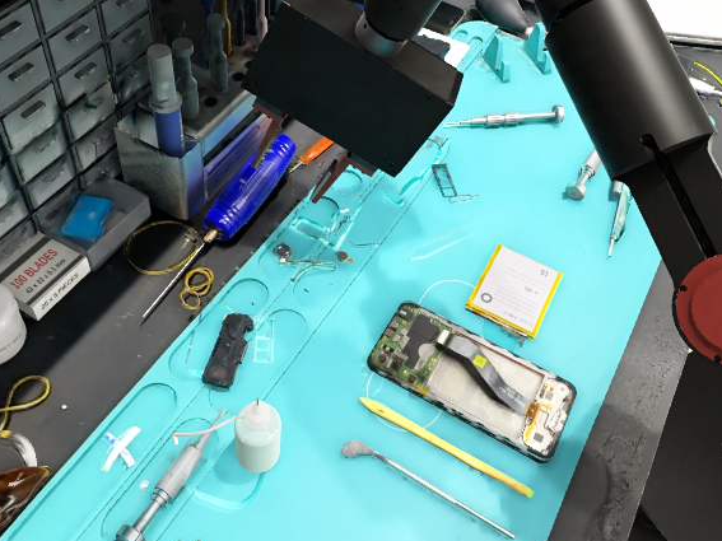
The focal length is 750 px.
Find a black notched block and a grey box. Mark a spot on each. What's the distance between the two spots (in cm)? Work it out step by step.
Black notched block: at (220, 367), depth ~ 58.2 cm
Grey box: at (121, 215), depth ~ 65.4 cm
Difference in the image plane ~ 15.2 cm
Depth difference = 65.4 - 58.2 = 7.2 cm
Straight-line distance = sqrt(difference in the image plane**2 + depth difference**2) = sqrt(15.2**2 + 7.2**2) = 16.8 cm
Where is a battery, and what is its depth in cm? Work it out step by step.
Pixel: (520, 279)
Opposite edges: (480, 277), (546, 310)
Apparent size = sqrt((546 - 480)**2 + (310 - 277)**2) = 74 px
Real size ~ 6.2 cm
Depth = focal length * real size / apparent size = 750 * 6.2 / 74 = 62.8 cm
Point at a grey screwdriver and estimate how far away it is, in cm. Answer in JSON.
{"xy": [125, 532], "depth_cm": 48.9}
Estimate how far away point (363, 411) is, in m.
0.577
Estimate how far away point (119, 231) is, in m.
0.655
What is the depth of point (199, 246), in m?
0.667
